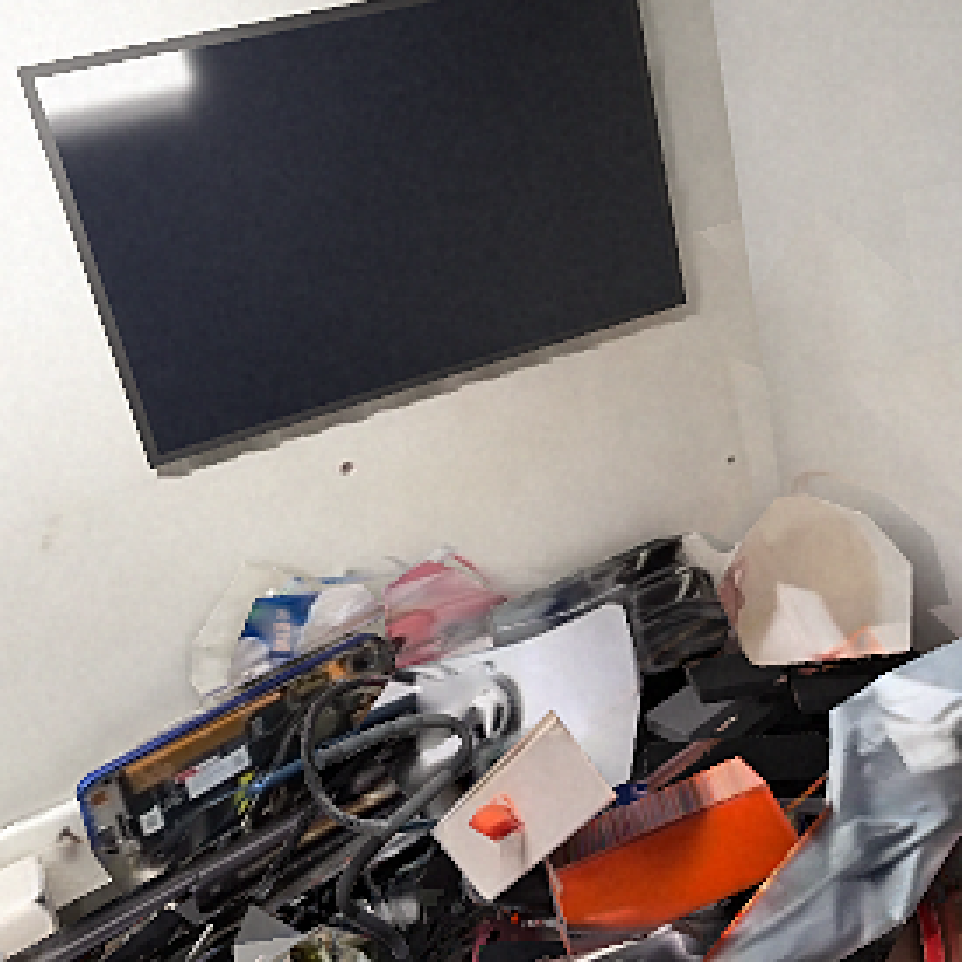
Determine whether the beige packaging at pixel column 844, row 571 is narrower than 5 centimetres. Reply YES or NO.
NO
